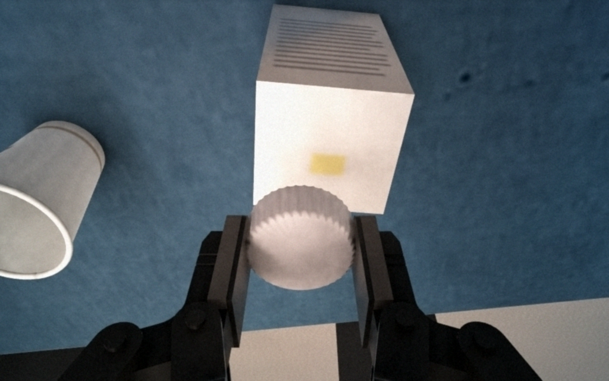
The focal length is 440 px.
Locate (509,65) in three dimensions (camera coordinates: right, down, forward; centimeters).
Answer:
(13.0, -7.9, 27.8)

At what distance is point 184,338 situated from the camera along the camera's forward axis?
10.5 centimetres

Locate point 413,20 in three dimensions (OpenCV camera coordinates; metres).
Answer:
(0.065, -0.101, 0.261)

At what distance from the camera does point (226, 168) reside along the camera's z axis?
1.073 feet

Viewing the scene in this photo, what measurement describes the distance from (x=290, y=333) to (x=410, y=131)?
5.058 feet

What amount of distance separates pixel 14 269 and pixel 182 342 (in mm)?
227

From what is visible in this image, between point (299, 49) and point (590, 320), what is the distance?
6.252ft

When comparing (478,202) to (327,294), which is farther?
(327,294)

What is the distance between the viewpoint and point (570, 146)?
314mm

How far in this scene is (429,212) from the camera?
13.87 inches

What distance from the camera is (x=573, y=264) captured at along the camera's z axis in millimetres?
388

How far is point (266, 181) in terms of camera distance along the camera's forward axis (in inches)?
7.79

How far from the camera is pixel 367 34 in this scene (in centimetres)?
22.6

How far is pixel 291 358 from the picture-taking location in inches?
71.83

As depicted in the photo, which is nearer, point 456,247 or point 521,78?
point 521,78

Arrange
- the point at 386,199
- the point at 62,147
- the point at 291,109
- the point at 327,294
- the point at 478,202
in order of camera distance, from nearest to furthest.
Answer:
1. the point at 291,109
2. the point at 386,199
3. the point at 62,147
4. the point at 478,202
5. the point at 327,294

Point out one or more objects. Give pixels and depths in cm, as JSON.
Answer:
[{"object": "white cap", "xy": [298, 241], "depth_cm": 13.7}, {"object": "white box", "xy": [319, 90], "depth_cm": 17.1}]

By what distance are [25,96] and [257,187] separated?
199 millimetres
